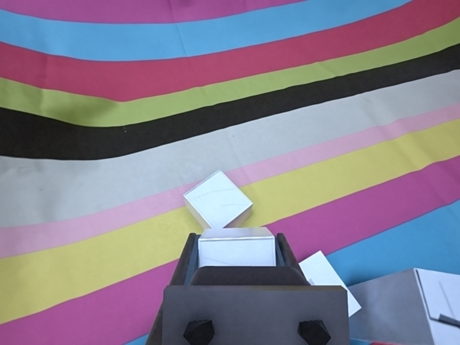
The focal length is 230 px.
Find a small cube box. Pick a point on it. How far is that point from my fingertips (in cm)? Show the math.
Where the fingertips would meet: pixel (236, 249), depth ≈ 13.4 cm
Small cube box: pixel (226, 200), depth ≈ 19.1 cm
Ahead = object depth − fingertip depth = 19.1 − 13.4 = 5.7 cm
Right of the fingertips ≈ -0.6 cm
Down from the fingertips ≈ -2.2 cm
Distance = √(ahead² + right² + down²) = √(5.7² + (-0.6)² + (-2.2)²) = 6.1 cm
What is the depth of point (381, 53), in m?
0.382
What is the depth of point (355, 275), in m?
0.192
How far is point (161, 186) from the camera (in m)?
0.233
